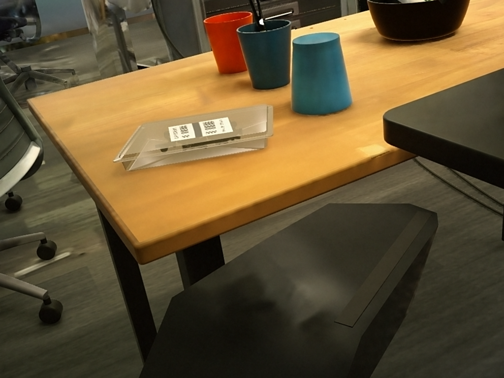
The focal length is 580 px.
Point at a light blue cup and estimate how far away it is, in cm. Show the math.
Position in the image: (310, 82)
Edges: (310, 34), (323, 114)
Apparent size = sqrt((323 - 310)**2 + (114 - 34)**2) = 81 px
Real size ~ 10.2 cm
Depth = focal length * real size / apparent size = 580 * 10.2 / 81 = 73.0 cm
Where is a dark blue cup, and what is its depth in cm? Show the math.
Position in the image: (276, 62)
Edges: (264, 31), (274, 89)
Apparent size = sqrt((274 - 264)**2 + (89 - 31)**2) = 59 px
Real size ~ 8.3 cm
Depth = focal length * real size / apparent size = 580 * 8.3 / 59 = 81.6 cm
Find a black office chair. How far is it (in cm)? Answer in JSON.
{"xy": [15, 205], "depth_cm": 233.7}
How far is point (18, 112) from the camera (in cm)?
166.6
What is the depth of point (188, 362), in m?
0.371
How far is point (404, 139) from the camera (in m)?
0.458
